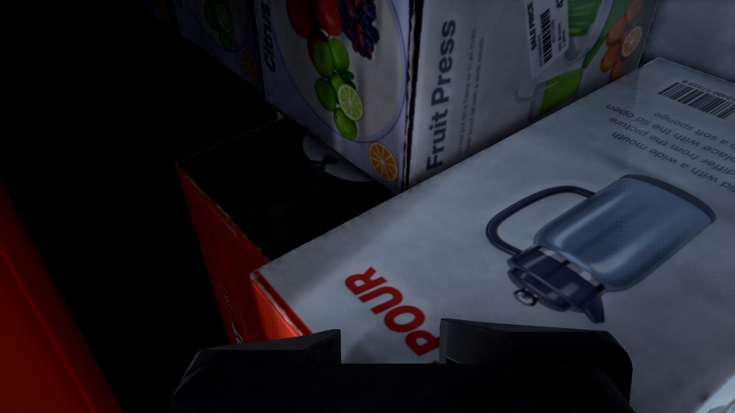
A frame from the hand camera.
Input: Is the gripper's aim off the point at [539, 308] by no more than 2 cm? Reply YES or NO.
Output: NO.
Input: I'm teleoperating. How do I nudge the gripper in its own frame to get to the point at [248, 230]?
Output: 2.2 in left, 0.4 in up and 3.4 in forward.
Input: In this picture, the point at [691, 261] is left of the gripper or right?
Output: Right.
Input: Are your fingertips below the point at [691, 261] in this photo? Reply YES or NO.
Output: YES.
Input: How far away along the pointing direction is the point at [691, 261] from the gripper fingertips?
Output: 1.3 in.
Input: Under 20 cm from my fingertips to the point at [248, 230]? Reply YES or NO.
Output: YES.
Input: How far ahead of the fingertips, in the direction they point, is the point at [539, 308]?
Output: 0.7 in.
